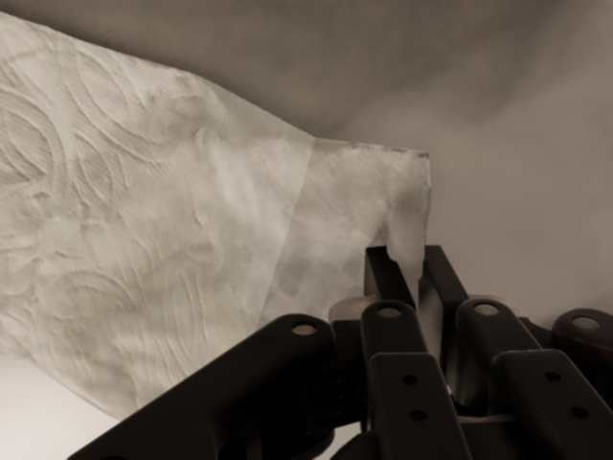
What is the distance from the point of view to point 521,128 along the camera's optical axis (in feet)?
0.675

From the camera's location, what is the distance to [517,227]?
229 mm

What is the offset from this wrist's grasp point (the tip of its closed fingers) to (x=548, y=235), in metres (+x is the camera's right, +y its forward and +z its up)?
(0.064, 0.056, 0.012)

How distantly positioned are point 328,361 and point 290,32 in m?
0.109

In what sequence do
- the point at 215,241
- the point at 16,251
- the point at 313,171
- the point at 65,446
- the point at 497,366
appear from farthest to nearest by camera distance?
the point at 65,446 → the point at 16,251 → the point at 215,241 → the point at 313,171 → the point at 497,366

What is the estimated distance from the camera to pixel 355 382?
0.403ft

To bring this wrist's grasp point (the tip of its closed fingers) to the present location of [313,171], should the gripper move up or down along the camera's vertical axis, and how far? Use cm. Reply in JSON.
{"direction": "up", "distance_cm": 2.9}

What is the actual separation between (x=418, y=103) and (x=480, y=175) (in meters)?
0.037

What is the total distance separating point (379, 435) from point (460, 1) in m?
0.139

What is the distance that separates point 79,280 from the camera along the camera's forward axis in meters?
0.215

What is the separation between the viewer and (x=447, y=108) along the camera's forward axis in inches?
7.94

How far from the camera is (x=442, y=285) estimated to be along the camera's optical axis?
0.478 feet

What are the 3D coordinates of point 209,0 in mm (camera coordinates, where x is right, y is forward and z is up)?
(-29, 182, 68)

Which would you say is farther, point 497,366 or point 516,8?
point 516,8

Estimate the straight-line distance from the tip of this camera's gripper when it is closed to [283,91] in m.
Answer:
0.072

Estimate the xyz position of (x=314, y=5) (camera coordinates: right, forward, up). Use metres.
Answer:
(0.002, 0.183, 0.067)

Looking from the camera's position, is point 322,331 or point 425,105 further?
point 425,105

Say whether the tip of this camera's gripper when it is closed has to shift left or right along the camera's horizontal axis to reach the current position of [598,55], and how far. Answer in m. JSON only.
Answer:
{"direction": "right", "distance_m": 0.064}

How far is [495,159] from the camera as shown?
0.212 m

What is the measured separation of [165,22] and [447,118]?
0.310ft

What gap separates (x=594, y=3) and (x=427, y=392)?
0.471 feet

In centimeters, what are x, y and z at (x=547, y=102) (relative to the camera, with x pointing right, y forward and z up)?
(7.8, 20.0, 4.2)

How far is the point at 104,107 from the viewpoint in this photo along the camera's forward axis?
0.187 metres

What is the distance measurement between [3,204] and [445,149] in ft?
0.500

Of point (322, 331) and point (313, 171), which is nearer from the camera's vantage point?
point (322, 331)

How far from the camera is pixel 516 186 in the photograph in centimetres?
21.9

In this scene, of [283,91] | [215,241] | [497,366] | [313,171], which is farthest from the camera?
[283,91]
